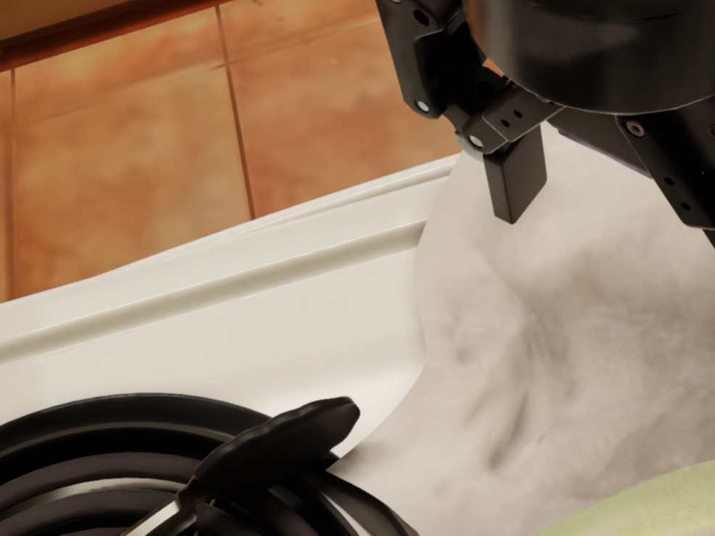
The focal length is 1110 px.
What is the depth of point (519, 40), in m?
0.223
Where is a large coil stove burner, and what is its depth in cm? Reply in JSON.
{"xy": [24, 485], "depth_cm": 37.4}
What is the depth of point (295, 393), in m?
0.385
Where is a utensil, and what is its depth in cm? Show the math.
Position in the image: (229, 463)
Opposite edges: (145, 516), (359, 409)
Size in the image = √((359 - 145)² + (516 - 409)²) = 239 px
Actual size ≈ 7.3 cm
Depth = focal length × actual size / size in the image = 1110 × 7.3 / 239 = 33.9 cm
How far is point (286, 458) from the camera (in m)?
0.350
